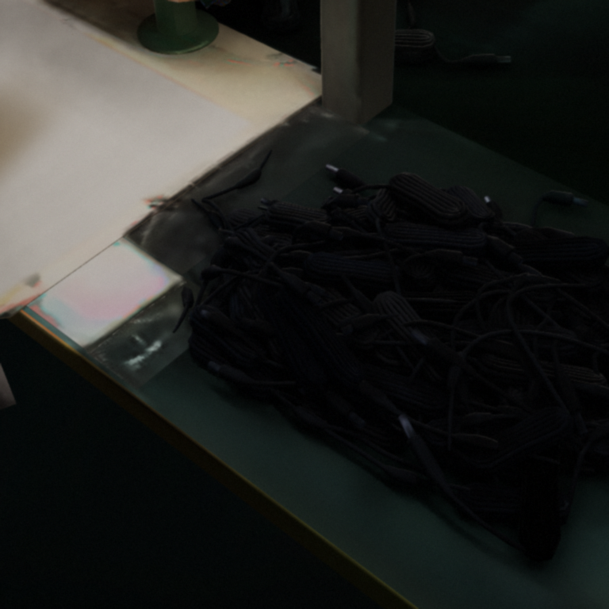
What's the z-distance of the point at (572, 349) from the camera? The point at (572, 349) sits about 684 mm away.
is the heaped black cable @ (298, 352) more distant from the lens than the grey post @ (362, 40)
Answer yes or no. No.
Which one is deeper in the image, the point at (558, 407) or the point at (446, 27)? That's the point at (446, 27).
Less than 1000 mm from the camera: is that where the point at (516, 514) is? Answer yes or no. Yes.
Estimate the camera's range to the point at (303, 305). Depth: 703 mm.
